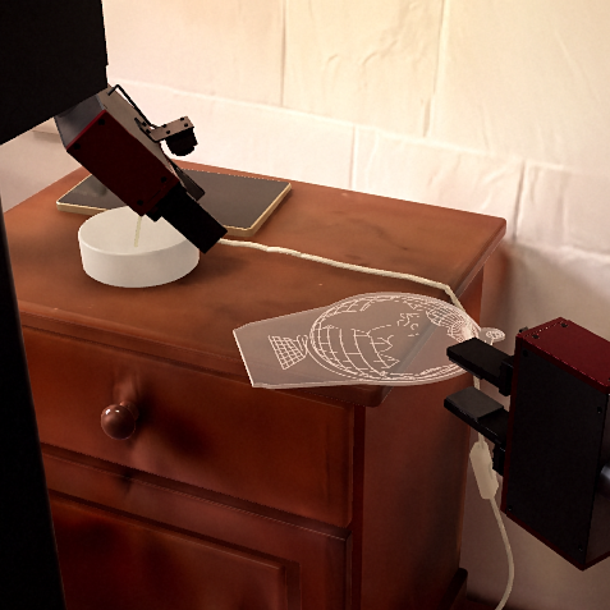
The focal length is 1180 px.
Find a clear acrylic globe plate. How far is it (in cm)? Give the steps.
Location: (413, 338)
Opposite edges: (236, 342), (503, 336)
Span in the image = sqrt((503 - 236)^2 + (342 - 336)^2) = 267 px
True span ≈ 21.0 cm
Depth = focal length * true span / span in the image = 1180 * 21.0 / 267 = 92.8 cm
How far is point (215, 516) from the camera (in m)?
1.00
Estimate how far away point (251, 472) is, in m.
0.96
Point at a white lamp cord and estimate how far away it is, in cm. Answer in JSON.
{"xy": [480, 464], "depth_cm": 107.7}
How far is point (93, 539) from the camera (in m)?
1.09
